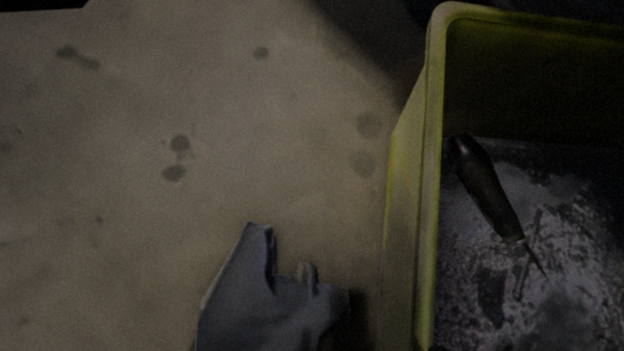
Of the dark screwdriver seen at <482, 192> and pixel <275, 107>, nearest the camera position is the dark screwdriver seen at <482, 192>.
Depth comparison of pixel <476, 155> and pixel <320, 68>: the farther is pixel <320, 68>.
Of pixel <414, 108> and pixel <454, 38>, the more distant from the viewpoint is pixel <414, 108>.
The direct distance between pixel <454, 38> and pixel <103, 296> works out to 0.39m.
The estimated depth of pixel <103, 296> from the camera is 0.28m.
